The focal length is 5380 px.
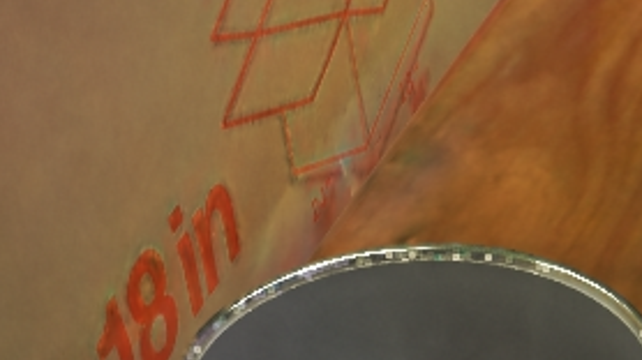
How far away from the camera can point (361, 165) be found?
4.946ft

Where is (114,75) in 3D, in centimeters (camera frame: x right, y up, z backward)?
(-5.3, 2.7, -136.9)

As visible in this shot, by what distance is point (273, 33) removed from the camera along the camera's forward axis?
4.747 ft

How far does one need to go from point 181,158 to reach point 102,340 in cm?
6.4

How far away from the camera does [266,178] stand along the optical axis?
1.445 metres

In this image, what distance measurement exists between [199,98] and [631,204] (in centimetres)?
11.7

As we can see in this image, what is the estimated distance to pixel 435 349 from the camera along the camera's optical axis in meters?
1.330

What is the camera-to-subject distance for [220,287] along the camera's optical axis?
1423 mm

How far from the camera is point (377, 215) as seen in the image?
55.89 inches

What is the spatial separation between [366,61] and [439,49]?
0.175 feet

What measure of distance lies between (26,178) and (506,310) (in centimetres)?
12.3

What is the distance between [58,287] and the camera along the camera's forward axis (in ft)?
4.401

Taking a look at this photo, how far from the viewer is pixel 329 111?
1.482m

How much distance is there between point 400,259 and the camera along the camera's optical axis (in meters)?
1.319

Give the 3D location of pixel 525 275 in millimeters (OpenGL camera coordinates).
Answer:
(50, -23, -1314)

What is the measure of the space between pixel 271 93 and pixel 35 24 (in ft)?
0.425

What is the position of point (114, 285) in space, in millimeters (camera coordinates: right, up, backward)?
(-52, -27, -1367)
